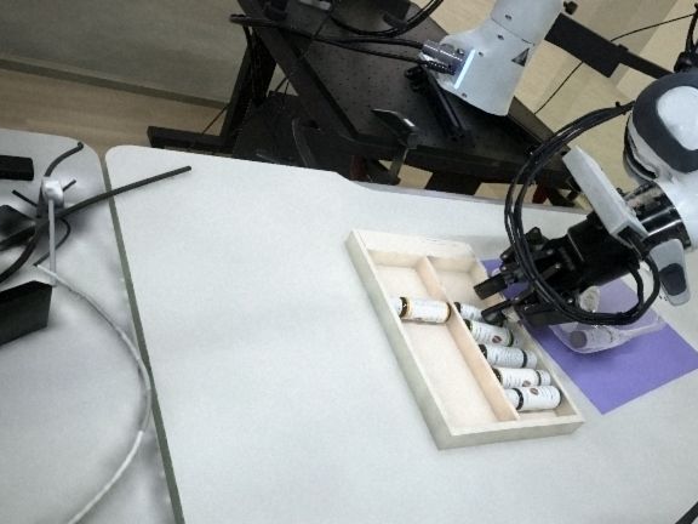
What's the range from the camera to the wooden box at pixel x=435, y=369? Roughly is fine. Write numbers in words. Sixty centimetres.
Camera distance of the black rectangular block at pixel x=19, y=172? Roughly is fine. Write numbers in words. Fifty-seven centimetres.
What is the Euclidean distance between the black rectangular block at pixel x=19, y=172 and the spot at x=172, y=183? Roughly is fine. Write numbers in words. Fifteen centimetres.
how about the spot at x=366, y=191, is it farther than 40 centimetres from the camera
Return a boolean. True
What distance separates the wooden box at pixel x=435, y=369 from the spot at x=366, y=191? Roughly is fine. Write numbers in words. Thirty-two centimetres.
